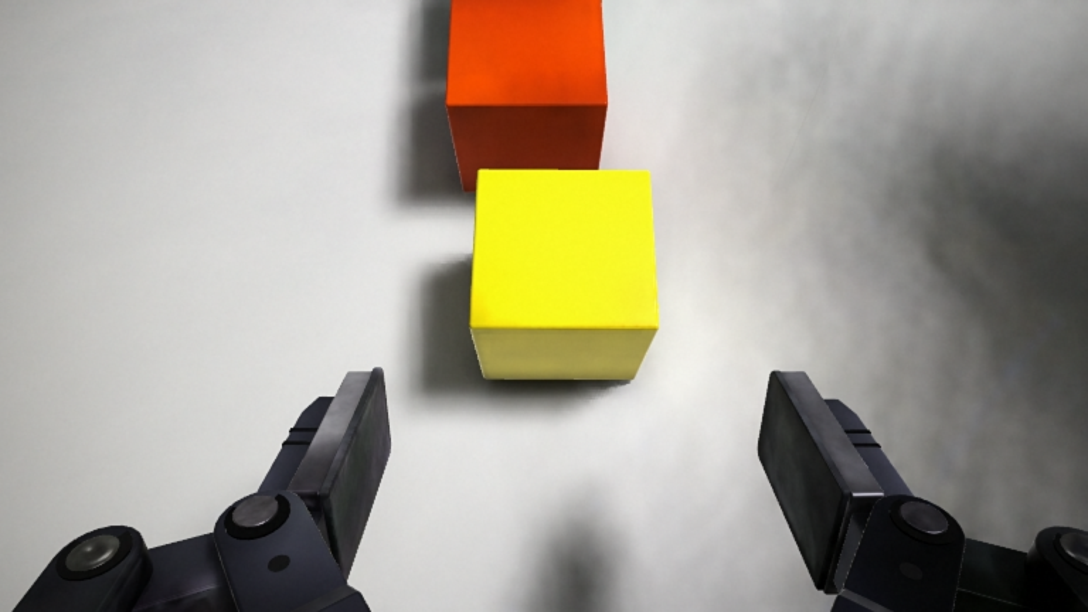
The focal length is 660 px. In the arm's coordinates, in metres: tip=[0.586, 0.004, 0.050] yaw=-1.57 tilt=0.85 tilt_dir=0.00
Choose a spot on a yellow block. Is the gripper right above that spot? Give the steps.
Yellow block: pixel (533, 319)
Spot straight below the gripper: (564, 440)
Error right in the image ≈ -0.010 m
Error up in the image ≈ 0.022 m
Image right, in the arm's axes = (cos(yaw), sin(yaw)) = (cos(-1.57), sin(-1.57)) = (0.001, -1.000)
Image up, in the arm's axes = (-sin(yaw), cos(yaw)) = (1.000, 0.001)
Move = error right · image right + error up · image up = -0.010 · (0.001, -1.000) + 0.022 · (1.000, 0.001) = (0.022, 0.010) m
Goal = tip + move = (0.586, 0.004) + (0.022, 0.010) = (0.608, 0.014) m
Distance to move = √(0.022² + 0.010²) = 0.024 m
Lined up (within 0.02 m)? 0.024 ≥ 0.02, so no
